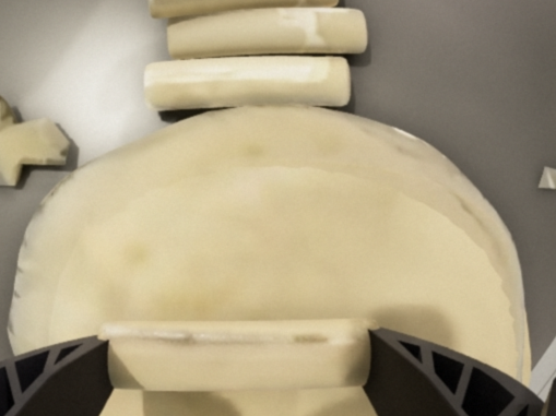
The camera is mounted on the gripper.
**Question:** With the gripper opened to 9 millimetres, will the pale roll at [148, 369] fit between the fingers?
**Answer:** nope

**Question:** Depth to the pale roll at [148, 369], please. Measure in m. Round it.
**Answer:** 0.11

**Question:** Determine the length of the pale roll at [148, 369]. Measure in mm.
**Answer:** 71

